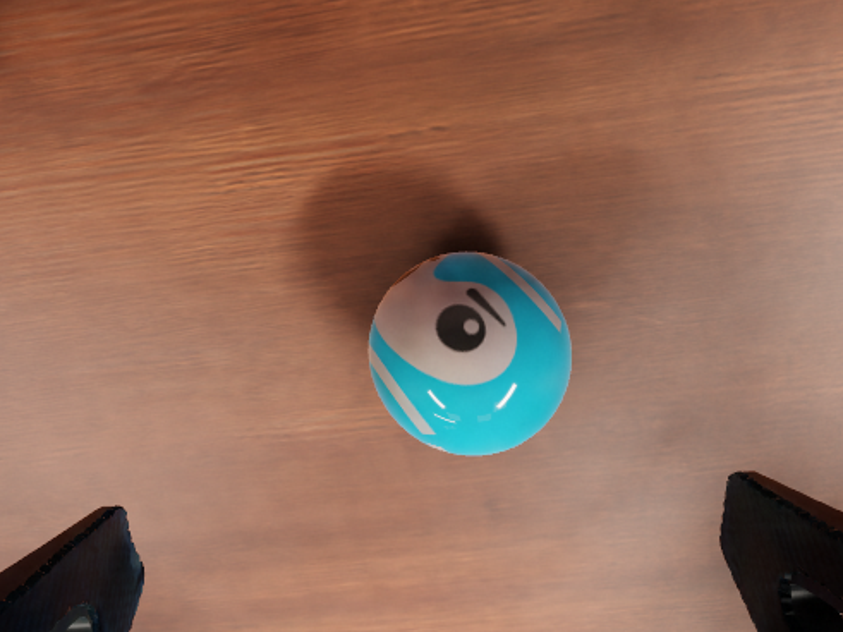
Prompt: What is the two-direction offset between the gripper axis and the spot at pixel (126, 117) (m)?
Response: Left by 0.089m, then up by 0.046m

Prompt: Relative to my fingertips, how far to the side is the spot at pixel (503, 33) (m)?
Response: Right by 0.030m

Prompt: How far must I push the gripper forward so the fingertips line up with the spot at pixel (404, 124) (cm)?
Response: 11.7cm

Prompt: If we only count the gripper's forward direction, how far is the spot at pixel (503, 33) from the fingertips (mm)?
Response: 118mm

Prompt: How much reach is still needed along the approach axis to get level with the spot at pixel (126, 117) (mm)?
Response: 120mm

